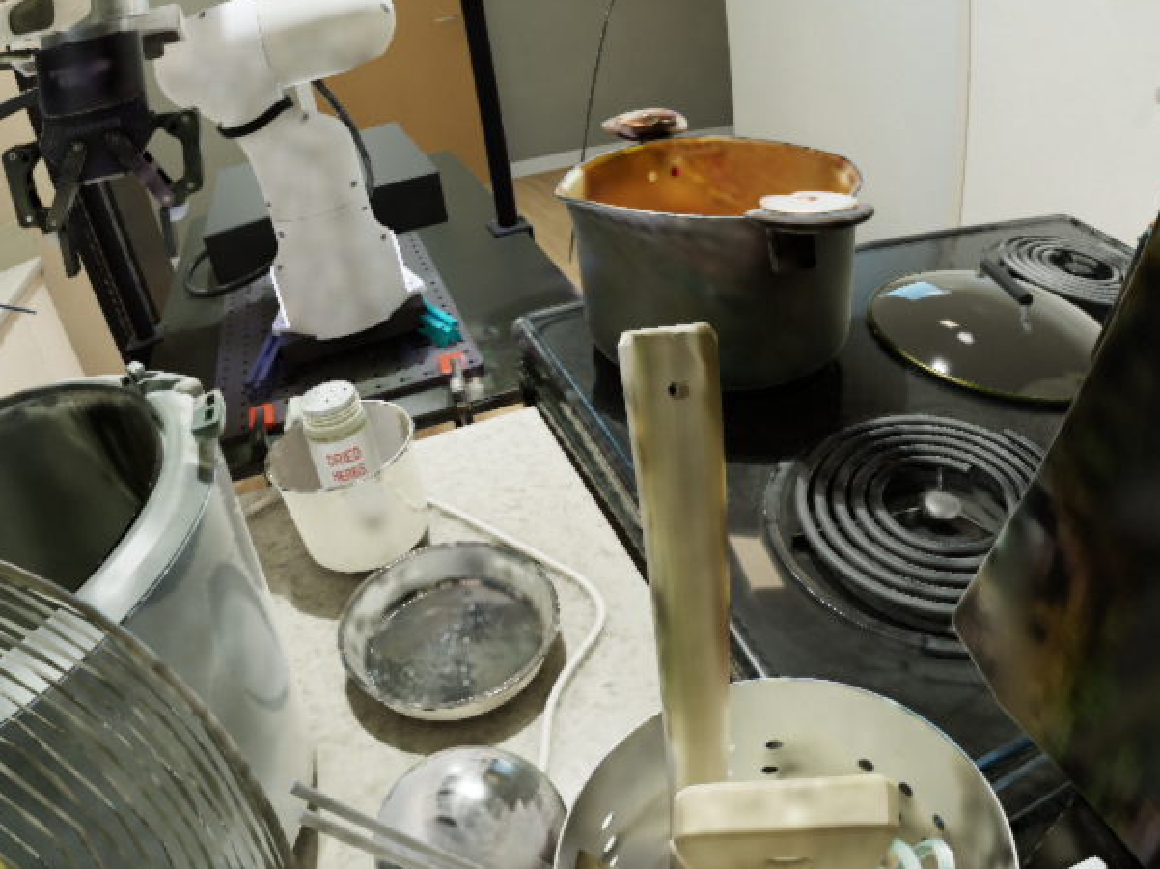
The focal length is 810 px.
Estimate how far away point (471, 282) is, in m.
1.025
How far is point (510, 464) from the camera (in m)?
0.628
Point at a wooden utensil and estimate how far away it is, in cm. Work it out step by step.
Position in the image: (686, 489)
Edges: (648, 585), (729, 576)
Span in pixels = sqrt((729 - 648)**2 + (585 - 576)**2) = 81 px
True span ~ 2.1 cm
Distance = focal length * true span / span in pixels = 810 * 2.1 / 81 = 21.0 cm
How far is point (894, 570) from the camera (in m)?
0.418
